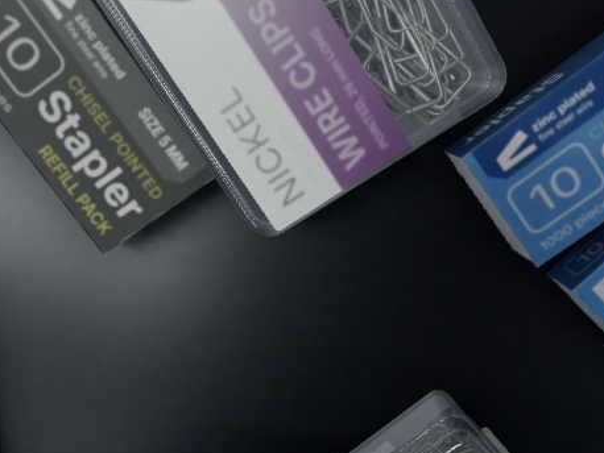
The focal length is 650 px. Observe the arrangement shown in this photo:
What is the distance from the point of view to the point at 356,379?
0.147m

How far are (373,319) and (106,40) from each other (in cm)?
7.9

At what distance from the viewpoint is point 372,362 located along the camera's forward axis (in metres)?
0.146

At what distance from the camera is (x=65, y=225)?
136mm

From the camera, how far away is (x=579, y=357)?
0.488 feet

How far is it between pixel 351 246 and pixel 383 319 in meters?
0.018

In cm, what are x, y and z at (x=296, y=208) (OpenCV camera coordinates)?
(-0.1, -0.3, 11.2)

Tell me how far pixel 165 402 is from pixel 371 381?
47 mm

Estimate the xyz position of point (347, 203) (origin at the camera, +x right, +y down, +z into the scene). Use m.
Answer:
(0.009, -0.005, 0.138)

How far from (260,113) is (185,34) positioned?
0.017 m

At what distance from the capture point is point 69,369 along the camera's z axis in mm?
143

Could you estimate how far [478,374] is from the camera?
0.487 feet

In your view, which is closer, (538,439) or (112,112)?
(112,112)

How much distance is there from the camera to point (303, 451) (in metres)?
0.150

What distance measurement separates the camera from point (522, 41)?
134mm

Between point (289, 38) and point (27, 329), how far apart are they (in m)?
0.086

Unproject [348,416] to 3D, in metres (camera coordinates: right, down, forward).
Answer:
(0.011, 0.044, 0.149)

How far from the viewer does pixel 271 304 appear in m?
0.142

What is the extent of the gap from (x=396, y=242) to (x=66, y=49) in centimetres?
7.6
